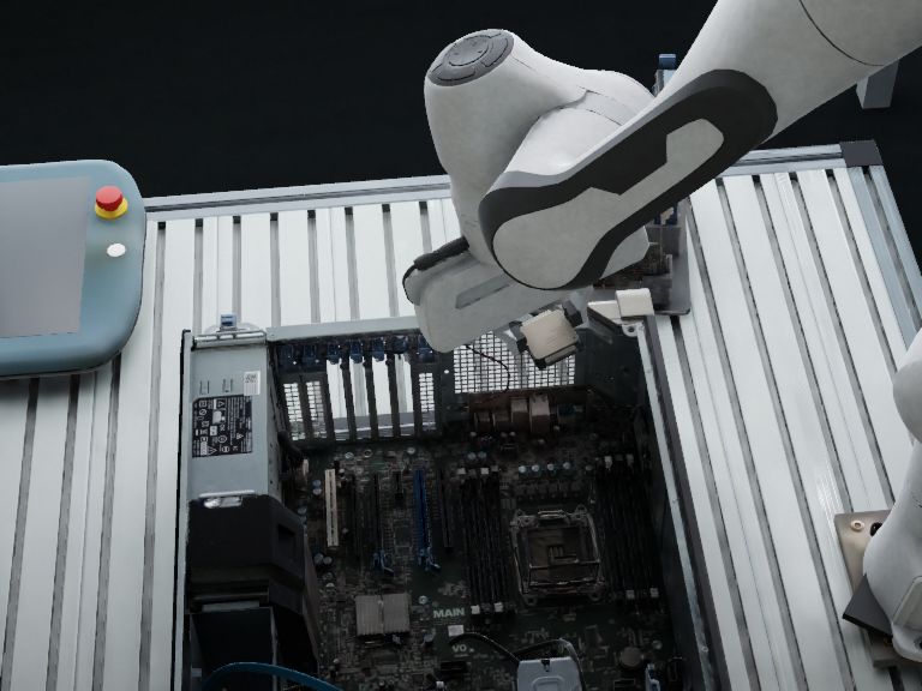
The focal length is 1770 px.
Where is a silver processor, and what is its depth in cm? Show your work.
Location: (542, 336)
Endpoints: (529, 347), (571, 327)
Apparent size = sqrt((571 - 529)**2 + (347 - 327)**2) = 47 px
Real size ~ 4.0 cm
Distance from the camera = focal length * real size / apparent size = 1770 * 4.0 / 47 = 150.6 cm
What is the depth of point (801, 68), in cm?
110.2
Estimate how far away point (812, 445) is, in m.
1.67
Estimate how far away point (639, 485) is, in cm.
161.1
